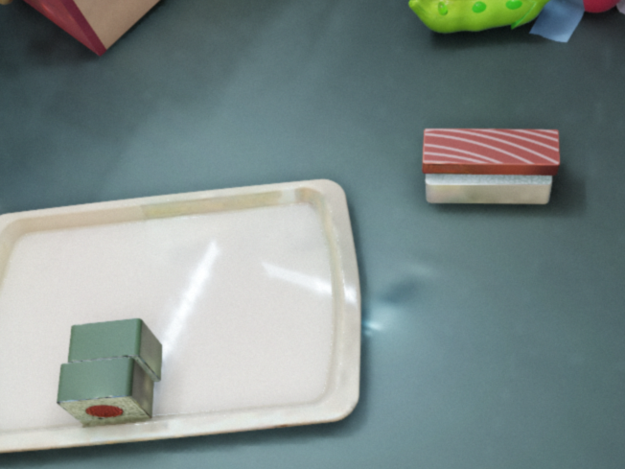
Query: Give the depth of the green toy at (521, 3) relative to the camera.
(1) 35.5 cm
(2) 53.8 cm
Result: (2)
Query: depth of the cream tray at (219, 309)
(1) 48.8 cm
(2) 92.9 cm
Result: (1)
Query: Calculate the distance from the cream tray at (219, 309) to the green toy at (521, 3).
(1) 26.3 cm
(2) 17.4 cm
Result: (1)
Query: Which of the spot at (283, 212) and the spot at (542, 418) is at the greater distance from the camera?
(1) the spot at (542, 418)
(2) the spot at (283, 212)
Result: (2)
